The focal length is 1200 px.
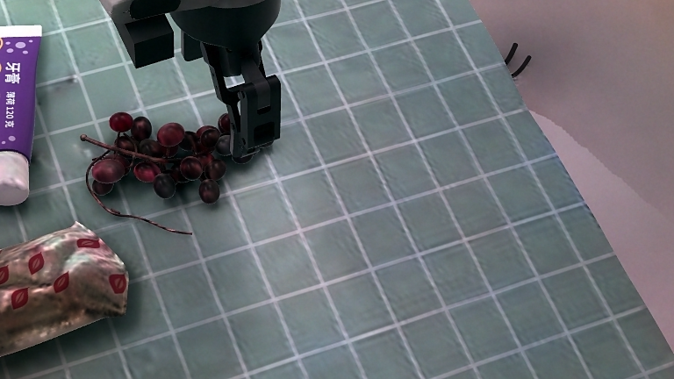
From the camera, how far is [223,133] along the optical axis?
95.2cm

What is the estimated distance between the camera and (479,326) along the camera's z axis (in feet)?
2.970

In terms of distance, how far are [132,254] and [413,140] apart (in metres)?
0.248

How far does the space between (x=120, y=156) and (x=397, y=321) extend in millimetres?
249

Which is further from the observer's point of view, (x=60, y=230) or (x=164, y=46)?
(x=60, y=230)

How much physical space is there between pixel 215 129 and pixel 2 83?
0.171 meters

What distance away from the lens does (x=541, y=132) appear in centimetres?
100.4

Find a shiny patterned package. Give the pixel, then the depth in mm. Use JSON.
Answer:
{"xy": [89, 290], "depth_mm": 853}

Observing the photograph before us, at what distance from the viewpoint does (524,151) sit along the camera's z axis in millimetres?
992

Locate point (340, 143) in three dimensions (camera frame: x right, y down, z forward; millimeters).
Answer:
(3, -37, 978)

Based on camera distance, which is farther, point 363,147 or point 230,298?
point 363,147

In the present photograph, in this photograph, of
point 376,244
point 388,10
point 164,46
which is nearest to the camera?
point 164,46

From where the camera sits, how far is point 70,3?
102.2 cm

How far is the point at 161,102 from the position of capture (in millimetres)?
979

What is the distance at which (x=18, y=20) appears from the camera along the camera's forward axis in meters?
1.006

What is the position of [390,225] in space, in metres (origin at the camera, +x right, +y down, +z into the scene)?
(0.042, 0.029, 0.942)

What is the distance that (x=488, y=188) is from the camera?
3.180ft

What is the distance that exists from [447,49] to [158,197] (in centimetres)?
28.6
